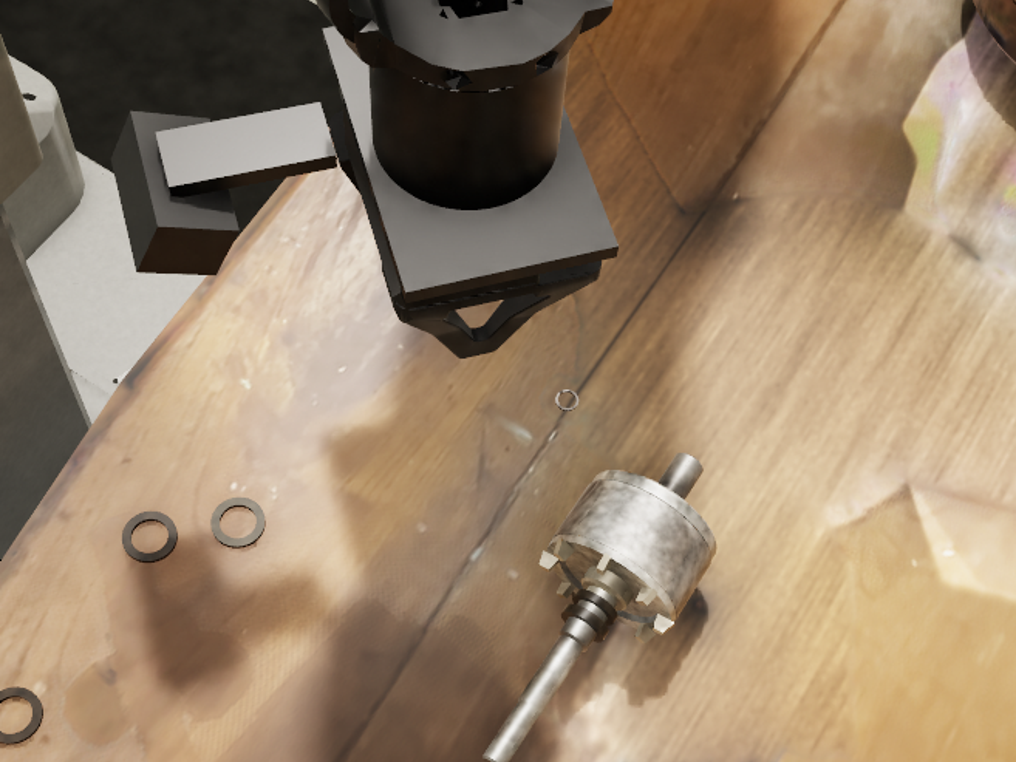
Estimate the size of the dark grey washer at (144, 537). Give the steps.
True size ~ 2.0 cm
Edge pixels: (122, 537), (177, 537)
Apparent size = 177 - 122 = 55 px
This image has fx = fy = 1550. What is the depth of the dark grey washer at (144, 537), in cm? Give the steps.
Distance = focal length * true size / apparent size = 1550 * 2.0 / 55 = 56.4 cm
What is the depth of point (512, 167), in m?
0.450
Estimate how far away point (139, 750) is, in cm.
53.8
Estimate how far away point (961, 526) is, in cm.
61.1
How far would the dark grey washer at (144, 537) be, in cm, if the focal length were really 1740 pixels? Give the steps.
Distance = focal length * true size / apparent size = 1740 * 2.0 / 55 = 63.3 cm
